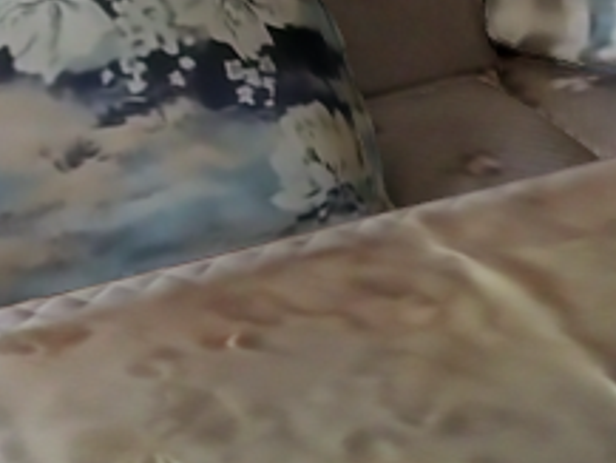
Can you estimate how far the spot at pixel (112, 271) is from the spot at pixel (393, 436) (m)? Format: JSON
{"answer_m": 0.71}

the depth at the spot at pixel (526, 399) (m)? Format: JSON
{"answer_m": 0.96}

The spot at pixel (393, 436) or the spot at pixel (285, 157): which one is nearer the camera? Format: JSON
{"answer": "spot at pixel (393, 436)"}

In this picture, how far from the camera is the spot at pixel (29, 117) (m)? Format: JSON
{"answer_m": 1.58}

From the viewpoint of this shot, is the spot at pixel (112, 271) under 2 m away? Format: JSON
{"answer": true}

